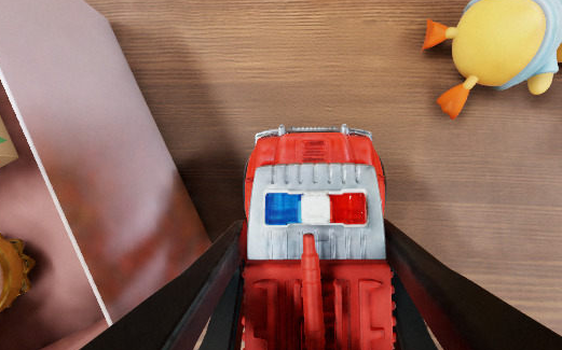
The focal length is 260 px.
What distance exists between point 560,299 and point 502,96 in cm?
13.7

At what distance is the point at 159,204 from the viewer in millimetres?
146

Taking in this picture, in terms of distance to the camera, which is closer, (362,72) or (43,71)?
(43,71)

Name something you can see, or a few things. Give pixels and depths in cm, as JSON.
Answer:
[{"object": "red toy fire truck", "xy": [299, 184], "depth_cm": 7.8}]

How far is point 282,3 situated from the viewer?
0.585ft

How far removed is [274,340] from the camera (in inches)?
2.95

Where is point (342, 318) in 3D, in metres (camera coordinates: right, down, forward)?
(0.018, 0.041, 0.075)

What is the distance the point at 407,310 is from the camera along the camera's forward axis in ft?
0.254

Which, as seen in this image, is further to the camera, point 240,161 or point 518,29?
point 240,161

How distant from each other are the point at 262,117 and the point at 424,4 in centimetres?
13.4

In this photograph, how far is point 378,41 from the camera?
6.70 inches

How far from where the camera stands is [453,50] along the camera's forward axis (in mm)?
147

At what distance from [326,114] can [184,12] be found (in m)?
0.122

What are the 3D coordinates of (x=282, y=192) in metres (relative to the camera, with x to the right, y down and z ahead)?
(0.001, 0.005, 0.075)

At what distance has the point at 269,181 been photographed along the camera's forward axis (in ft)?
0.261

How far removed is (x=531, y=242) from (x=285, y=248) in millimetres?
182

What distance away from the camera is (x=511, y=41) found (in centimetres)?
11.7

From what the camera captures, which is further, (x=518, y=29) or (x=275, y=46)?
(x=275, y=46)
